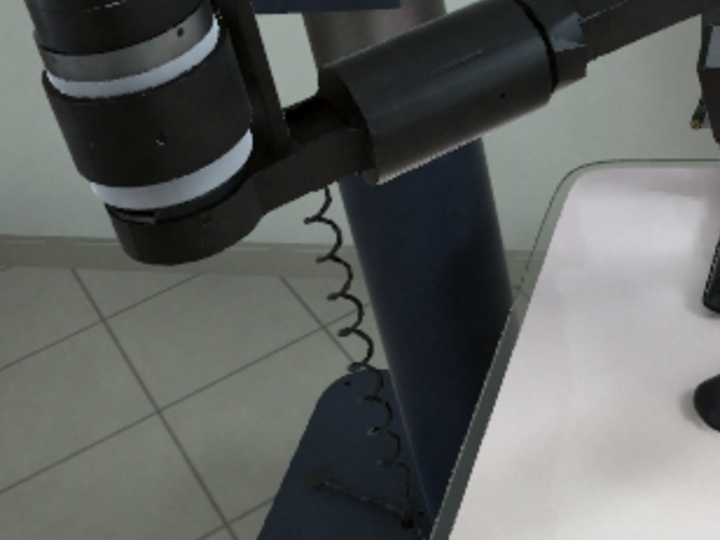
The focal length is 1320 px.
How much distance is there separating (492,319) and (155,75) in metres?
0.893

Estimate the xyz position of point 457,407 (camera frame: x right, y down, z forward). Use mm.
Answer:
(107, 151, 1473)

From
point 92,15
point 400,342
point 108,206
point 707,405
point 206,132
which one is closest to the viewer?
point 92,15

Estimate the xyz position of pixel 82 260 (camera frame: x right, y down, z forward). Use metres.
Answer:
(-0.568, -0.022, 2.777)

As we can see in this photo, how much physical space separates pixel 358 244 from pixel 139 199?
78.5 centimetres

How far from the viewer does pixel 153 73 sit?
1.863 ft

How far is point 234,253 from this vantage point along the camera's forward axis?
262.2 cm

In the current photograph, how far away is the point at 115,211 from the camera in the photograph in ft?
2.056

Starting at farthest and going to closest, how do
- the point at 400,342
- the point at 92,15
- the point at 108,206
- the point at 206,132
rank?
the point at 400,342 > the point at 108,206 > the point at 206,132 > the point at 92,15

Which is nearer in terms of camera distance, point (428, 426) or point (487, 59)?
point (487, 59)

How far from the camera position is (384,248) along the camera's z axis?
1.351 m

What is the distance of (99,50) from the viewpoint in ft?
1.837

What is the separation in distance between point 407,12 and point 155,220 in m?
0.632

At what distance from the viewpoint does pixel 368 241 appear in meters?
1.361

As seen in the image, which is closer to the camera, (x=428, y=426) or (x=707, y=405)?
(x=707, y=405)

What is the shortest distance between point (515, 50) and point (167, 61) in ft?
0.613

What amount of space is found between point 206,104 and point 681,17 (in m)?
0.289

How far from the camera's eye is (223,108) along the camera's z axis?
23.39 inches

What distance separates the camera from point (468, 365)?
143.8 centimetres

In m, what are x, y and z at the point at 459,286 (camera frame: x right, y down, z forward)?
(0.103, 0.017, 1.374)

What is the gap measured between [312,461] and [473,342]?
47.6 cm

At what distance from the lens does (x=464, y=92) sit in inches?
25.77

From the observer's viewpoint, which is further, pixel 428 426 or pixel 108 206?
pixel 428 426
